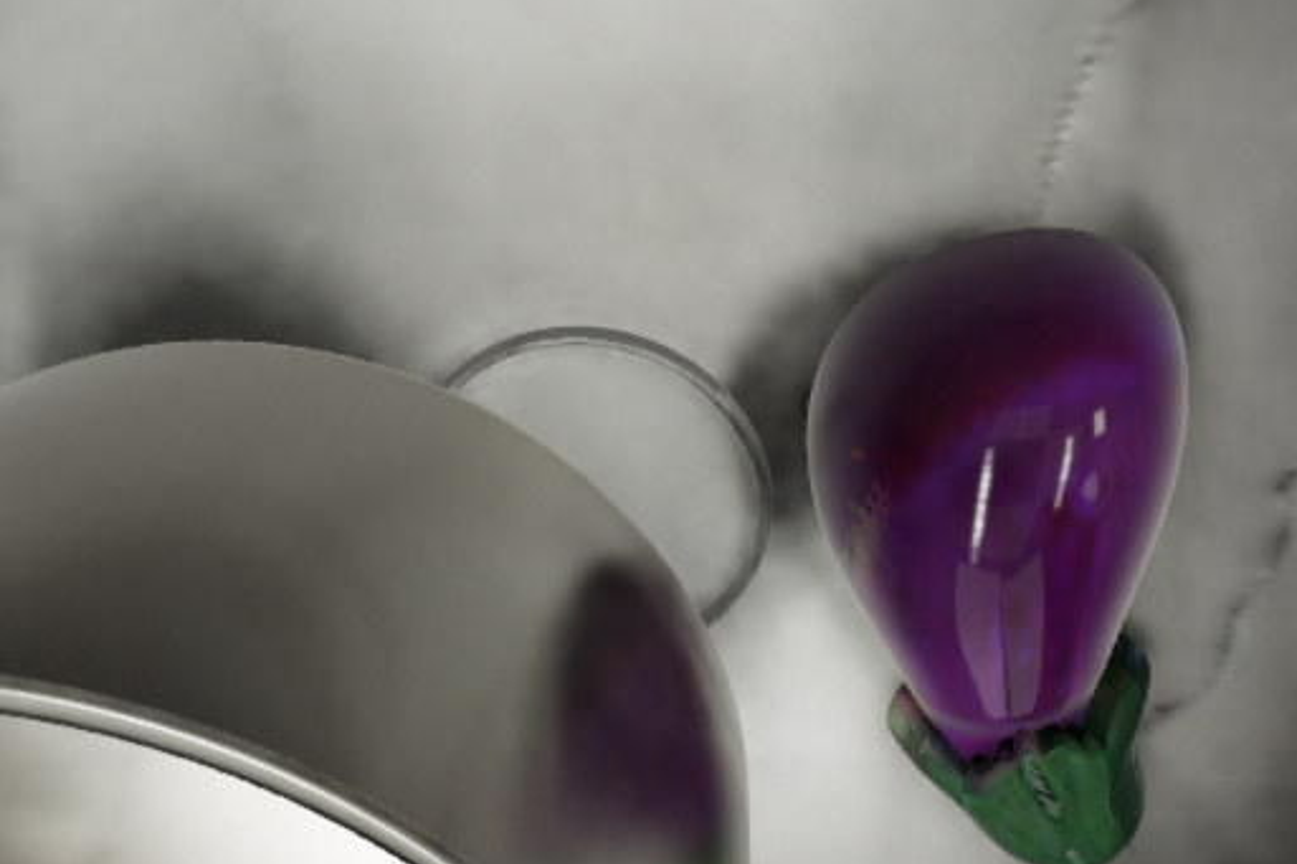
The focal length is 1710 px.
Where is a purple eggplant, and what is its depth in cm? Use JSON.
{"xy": [984, 571], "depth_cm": 16.6}
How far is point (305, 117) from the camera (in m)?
0.168
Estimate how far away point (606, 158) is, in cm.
17.0
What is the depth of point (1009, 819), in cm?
19.4
